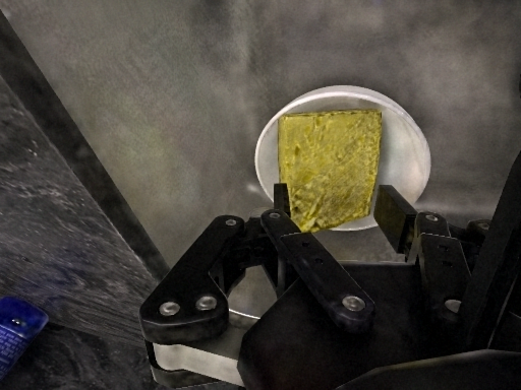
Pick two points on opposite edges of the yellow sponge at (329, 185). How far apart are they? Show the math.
Real size ≈ 8.5 cm
Opposite edges: (329, 110), (329, 228)
Size in the image = 228 - 110 = 118 px
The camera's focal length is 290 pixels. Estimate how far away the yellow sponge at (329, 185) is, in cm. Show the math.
Depth = focal length * real size / size in the image = 290 * 8.5 / 118 = 20.9 cm
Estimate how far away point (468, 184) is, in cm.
23.4
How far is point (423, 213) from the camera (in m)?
0.125
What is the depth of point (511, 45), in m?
0.171
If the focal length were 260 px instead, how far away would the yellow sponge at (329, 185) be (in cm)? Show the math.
Depth = focal length * real size / size in the image = 260 * 8.5 / 118 = 18.7 cm
